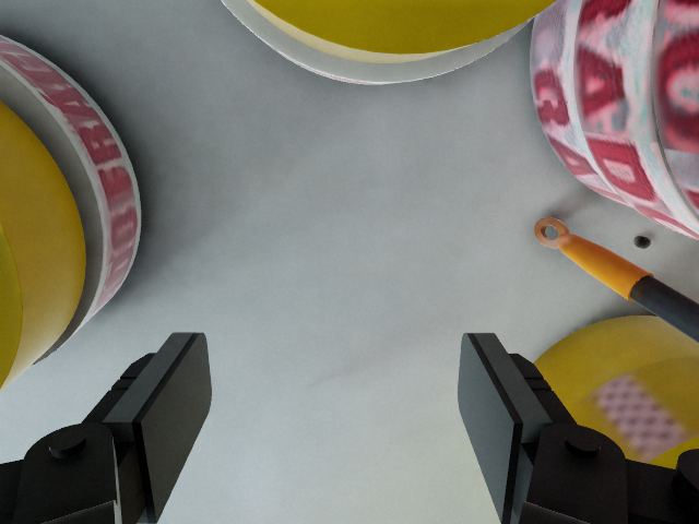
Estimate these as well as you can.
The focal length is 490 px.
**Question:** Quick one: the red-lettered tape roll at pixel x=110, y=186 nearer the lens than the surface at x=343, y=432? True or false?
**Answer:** True

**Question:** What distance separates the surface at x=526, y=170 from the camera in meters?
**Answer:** About 0.223 m

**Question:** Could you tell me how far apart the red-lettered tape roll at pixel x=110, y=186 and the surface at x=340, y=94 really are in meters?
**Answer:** About 0.101 m

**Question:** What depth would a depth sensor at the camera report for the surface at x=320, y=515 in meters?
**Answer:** About 0.286 m

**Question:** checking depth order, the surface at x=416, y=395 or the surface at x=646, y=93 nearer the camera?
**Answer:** The surface at x=646, y=93

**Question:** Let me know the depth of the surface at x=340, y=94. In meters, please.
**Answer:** About 0.208 m

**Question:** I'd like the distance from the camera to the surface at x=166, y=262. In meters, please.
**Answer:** About 0.230 m

